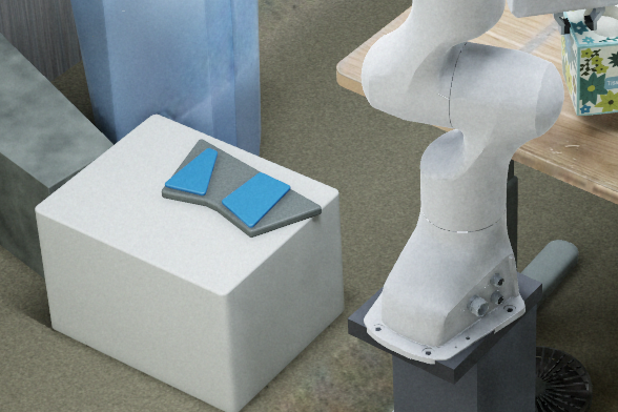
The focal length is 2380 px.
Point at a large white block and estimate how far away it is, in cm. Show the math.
Position in the image: (187, 259)
Edge pixels: (54, 191), (329, 324)
Size in the image = √((329 - 54)² + (324 - 191)²) = 305 px
Real size ≈ 55.4 cm
Depth = focal length × real size / size in the image = 2380 × 55.4 / 305 = 432.3 cm
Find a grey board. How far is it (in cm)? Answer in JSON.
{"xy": [229, 181], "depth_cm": 425.6}
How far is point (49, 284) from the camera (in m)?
4.31
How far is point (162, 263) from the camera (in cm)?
410.0
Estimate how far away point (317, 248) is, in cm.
426.0
